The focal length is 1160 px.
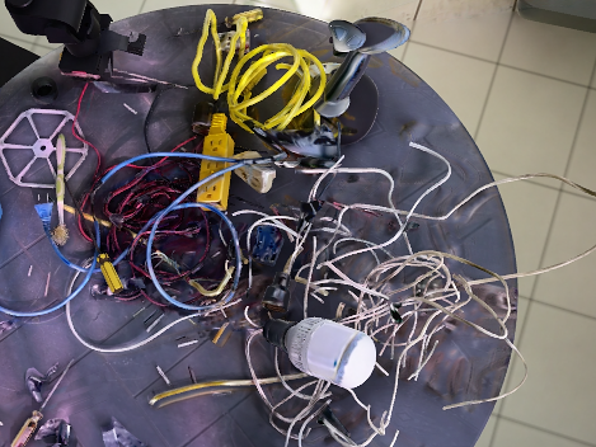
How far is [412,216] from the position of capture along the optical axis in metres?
1.824

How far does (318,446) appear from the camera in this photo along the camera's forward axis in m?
1.698

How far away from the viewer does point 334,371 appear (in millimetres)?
1594

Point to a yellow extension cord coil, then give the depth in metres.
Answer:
(304, 141), 1.813 metres

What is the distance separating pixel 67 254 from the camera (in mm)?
1814

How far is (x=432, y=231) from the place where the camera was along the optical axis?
181.4 centimetres

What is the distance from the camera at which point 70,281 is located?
1.789 m

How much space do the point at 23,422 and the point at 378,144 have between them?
2.300 ft

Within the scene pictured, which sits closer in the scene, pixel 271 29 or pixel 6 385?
pixel 6 385

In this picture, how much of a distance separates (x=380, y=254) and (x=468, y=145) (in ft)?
0.759

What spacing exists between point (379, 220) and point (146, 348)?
41.1 cm

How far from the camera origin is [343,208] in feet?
5.902

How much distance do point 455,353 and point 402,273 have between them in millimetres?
146

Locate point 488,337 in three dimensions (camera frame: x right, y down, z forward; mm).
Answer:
(284, 170, 1752)

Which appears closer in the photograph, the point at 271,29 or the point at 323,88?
the point at 323,88

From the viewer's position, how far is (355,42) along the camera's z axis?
1.708 m

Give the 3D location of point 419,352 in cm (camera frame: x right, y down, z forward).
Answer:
(18.2, 19.2, 174.6)
